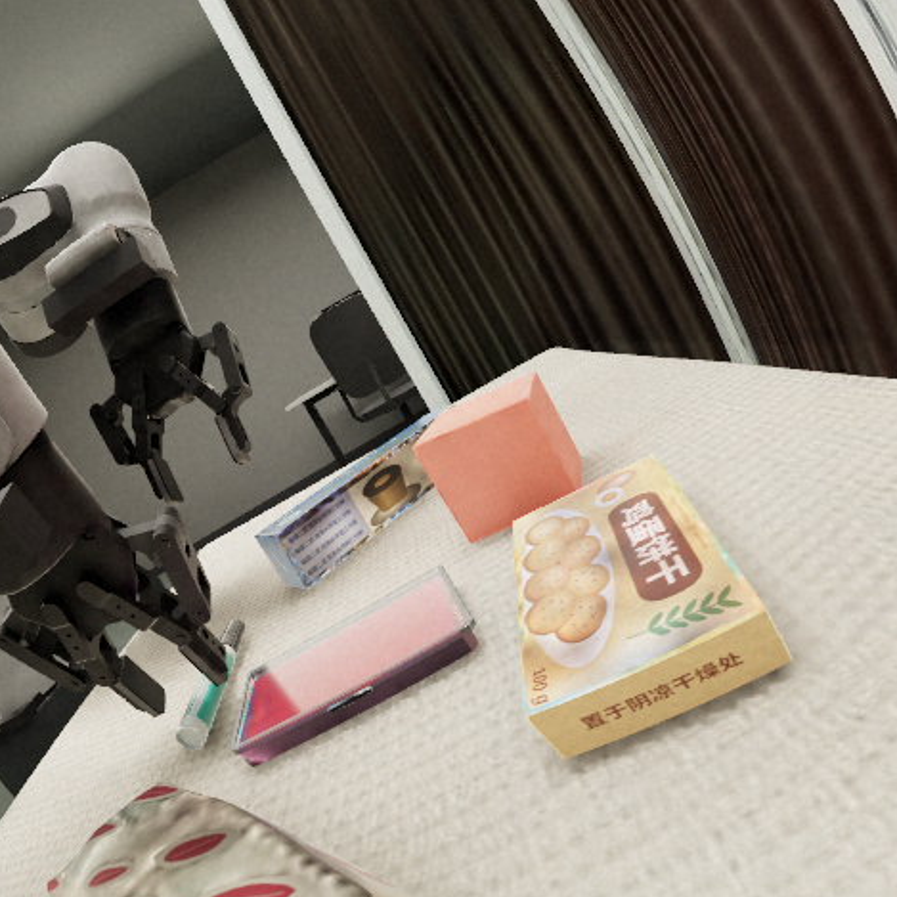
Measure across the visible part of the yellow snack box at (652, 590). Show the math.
Actual size ≈ 7.4 cm
Opposite edges: (520, 655), (727, 554)
Size in pixels = √((727 - 520)² + (655 - 554)²) = 230 px
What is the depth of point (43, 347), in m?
0.519
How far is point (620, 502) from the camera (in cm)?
27.2
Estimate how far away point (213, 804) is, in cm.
16.4
